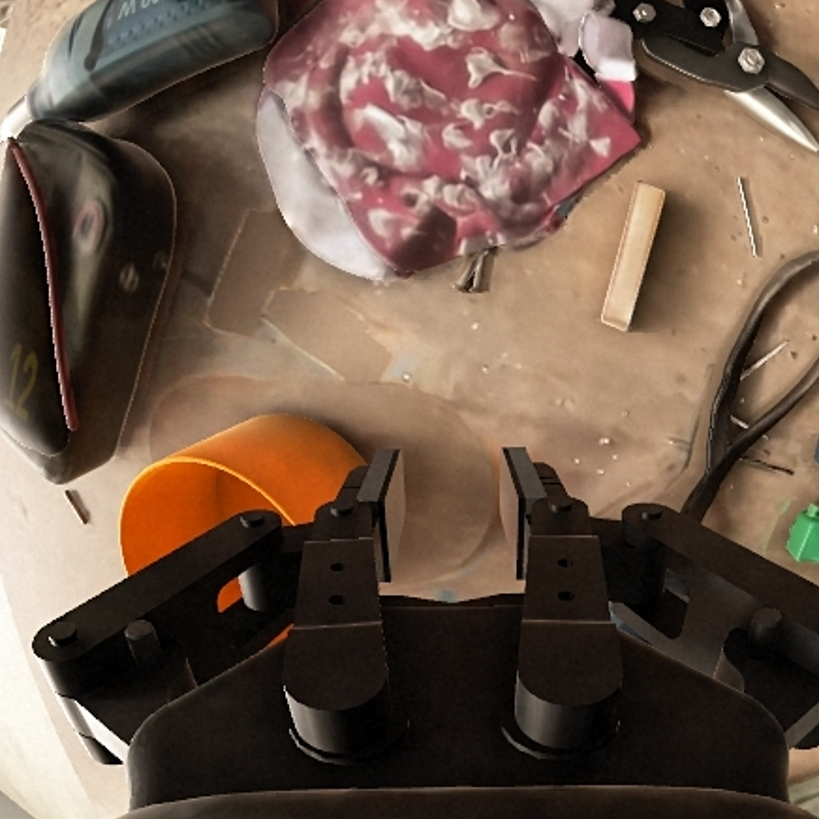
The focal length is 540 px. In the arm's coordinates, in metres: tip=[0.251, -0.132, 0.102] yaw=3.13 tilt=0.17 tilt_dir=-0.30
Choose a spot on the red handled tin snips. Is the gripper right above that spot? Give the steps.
Red handled tin snips: pixel (680, 32)
Where the gripper would land: (490, 400)
Gap right in the image ≈ 0.093 m
Gap up in the image ≈ 0.177 m
Image right, in the arm's axes = (cos(yaw), sin(yaw)) = (cos(3.13), sin(3.13)) = (-1.000, 0.012)
Image up, in the arm's axes = (-sin(yaw), cos(yaw)) = (-0.012, -1.000)
Move = gap right · image right + gap up · image up = 0.093 · (-1.000, 0.012) + 0.177 · (-0.012, -1.000) = (-0.095, -0.176) m
Target = tip + move = (0.251, -0.132) + (-0.095, -0.176) = (0.156, -0.308) m
Distance to move = √((-0.095)² + (-0.176)²) = 0.200 m
Lined up (within 0.02 m)? 0.200 ≥ 0.02, so no
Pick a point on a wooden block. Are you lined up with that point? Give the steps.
Wooden block: pixel (626, 299)
Where the gripper would land: (490, 400)
Gap right in the image ≈ 0.062 m
Gap up in the image ≈ 0.050 m
Image right, in the arm's axes = (cos(yaw), sin(yaw)) = (cos(3.13), sin(3.13)) = (-1.000, 0.012)
Image up, in the arm's axes = (-sin(yaw), cos(yaw)) = (-0.012, -1.000)
Move = gap right · image right + gap up · image up = 0.062 · (-1.000, 0.012) + 0.050 · (-0.012, -1.000) = (-0.063, -0.049) m
Target = tip + move = (0.251, -0.132) + (-0.063, -0.049) = (0.188, -0.181) m
Distance to move = √((-0.063)² + (-0.049)²) = 0.080 m
Lined up (within 0.02 m)? 0.080 ≥ 0.02, so no
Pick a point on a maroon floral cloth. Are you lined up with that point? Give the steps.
Maroon floral cloth: pixel (432, 138)
Where the gripper would land: (490, 400)
Gap right in the image ≈ -0.022 m
Gap up in the image ≈ 0.124 m
Image right, in the arm's axes = (cos(yaw), sin(yaw)) = (cos(3.13), sin(3.13)) = (-1.000, 0.012)
Image up, in the arm's axes = (-sin(yaw), cos(yaw)) = (-0.012, -1.000)
Move = gap right · image right + gap up · image up = -0.022 · (-1.000, 0.012) + 0.124 · (-0.012, -1.000) = (0.021, -0.124) m
Target = tip + move = (0.251, -0.132) + (0.021, -0.124) = (0.272, -0.256) m
Distance to move = √(0.021² + (-0.124)²) = 0.126 m
Lined up (within 0.02 m)? 0.126 ≥ 0.02, so no
